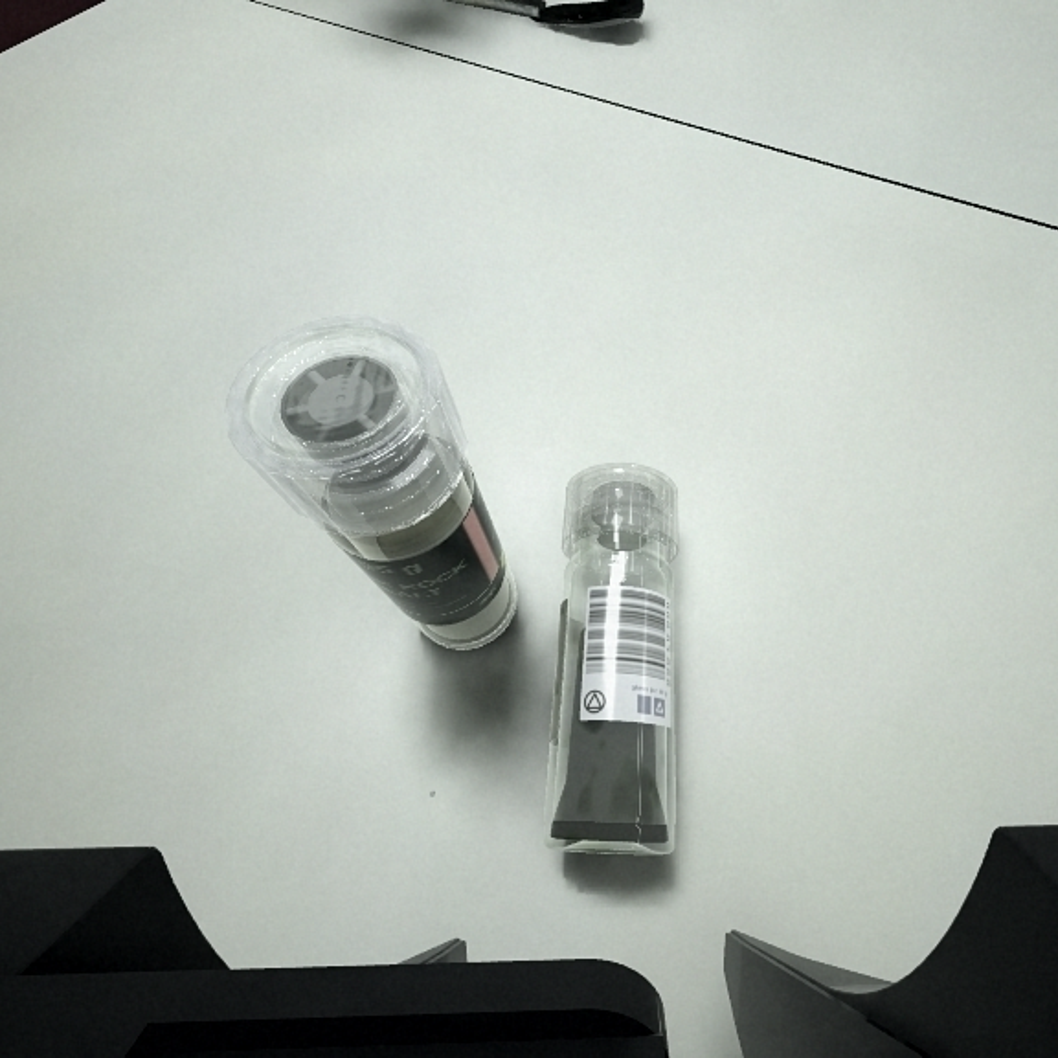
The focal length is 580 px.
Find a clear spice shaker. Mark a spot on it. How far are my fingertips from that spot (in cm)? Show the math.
Where the fingertips would meet: at (596, 951), depth ≈ 13.6 cm
Clear spice shaker: at (608, 511), depth ≈ 21.4 cm
Ahead = object depth - fingertip depth = 21.4 - 13.6 = 7.8 cm
Right of the fingertips ≈ 0.2 cm
Down from the fingertips ≈ -10.6 cm
Total distance = sqrt(ahead^2 + right^2 + down^2) = sqrt(7.8^2 + 0.2^2 + (-10.6)^2) = 13.2 cm
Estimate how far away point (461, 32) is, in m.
0.476
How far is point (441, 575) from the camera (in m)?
0.172
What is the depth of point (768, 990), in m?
0.104
